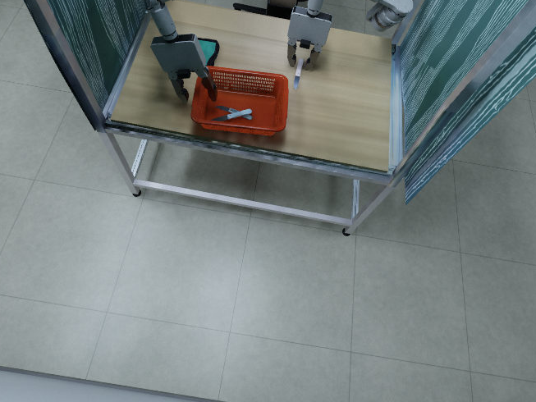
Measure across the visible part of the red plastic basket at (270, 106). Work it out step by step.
Physical size ≈ 35.7 cm
Edges: (193, 95), (287, 106)
Size in the image = √((287 - 193)² + (106 - 95)²) = 95 px
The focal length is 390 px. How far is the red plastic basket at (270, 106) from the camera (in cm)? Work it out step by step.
Distance from the camera = focal length × physical size / size in the image = 390 × 35.7 / 95 = 146.6 cm
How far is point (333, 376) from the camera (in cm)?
186.2
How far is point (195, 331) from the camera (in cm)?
188.9
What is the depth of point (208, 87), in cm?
143.7
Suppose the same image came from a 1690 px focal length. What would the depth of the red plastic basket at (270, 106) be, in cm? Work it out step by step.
Distance from the camera = focal length × physical size / size in the image = 1690 × 35.7 / 95 = 635.1 cm
